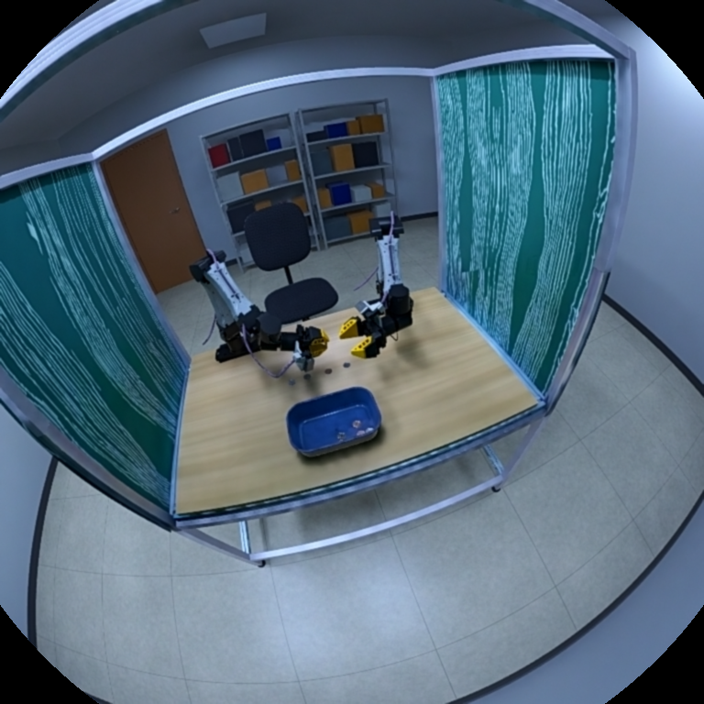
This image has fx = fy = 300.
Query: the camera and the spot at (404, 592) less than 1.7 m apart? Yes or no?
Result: yes
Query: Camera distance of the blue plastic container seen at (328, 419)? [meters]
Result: 0.838 m
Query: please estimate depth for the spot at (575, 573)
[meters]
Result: 0.832 m
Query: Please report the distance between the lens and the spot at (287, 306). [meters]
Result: 1.811 m
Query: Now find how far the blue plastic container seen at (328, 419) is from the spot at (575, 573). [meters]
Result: 1.382 m
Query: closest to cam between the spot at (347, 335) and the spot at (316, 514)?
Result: the spot at (347, 335)
